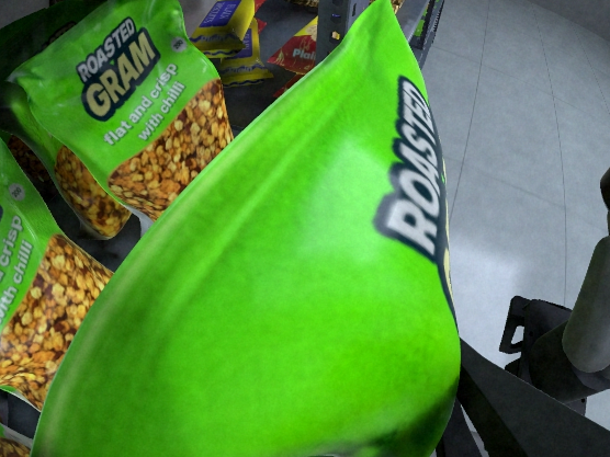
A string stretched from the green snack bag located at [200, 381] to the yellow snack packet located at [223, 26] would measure forty-nine centimetres.
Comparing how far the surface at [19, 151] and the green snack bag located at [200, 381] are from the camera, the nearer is the green snack bag located at [200, 381].
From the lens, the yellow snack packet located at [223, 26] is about forty-two centimetres away.
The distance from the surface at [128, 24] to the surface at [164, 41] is four centimetres.
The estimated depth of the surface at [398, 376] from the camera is six centimetres.
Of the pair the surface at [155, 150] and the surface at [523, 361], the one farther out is the surface at [155, 150].
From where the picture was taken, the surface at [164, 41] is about twenty-seven centimetres away.
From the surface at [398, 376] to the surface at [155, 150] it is twenty-six centimetres.
